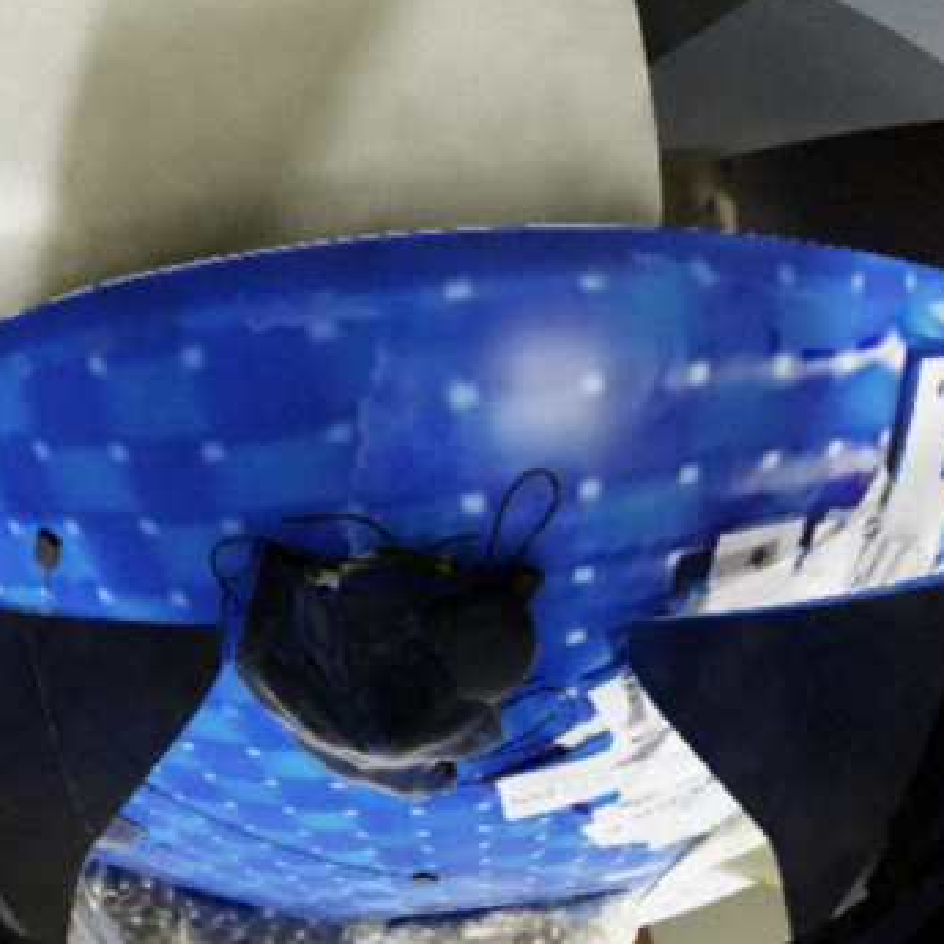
(1) Looking at the image, is the surface at x=135, y=258 situated on the gripper's left or right?
Solution: Left
(2) How much does the wrist need to advance for the fingertips to be even with the surface at x=135, y=258 (centimeters)?
Solution: 1.1 centimetres
(3) What's the range from the camera to the surface at x=898, y=532 (centimeters)?
Solution: 10.0 centimetres
(4) Which way to the surface at x=898, y=532 from the tool tip, left or right?
Solution: Right
(5) How far must you still advance to be level with the surface at x=428, y=918 (centimeters)?
Solution: 10.2 centimetres
(6) In end-effector terms, how much left/right and up/down until the tool tip points at the surface at x=428, y=918 (centimeters)?
Solution: 0.6 centimetres to the right, 24.6 centimetres down
(7) What's the vertical misalignment between the gripper heading and the surface at x=898, y=532, seen in the wrist cam (centimeters)?
Solution: 1.1 centimetres up
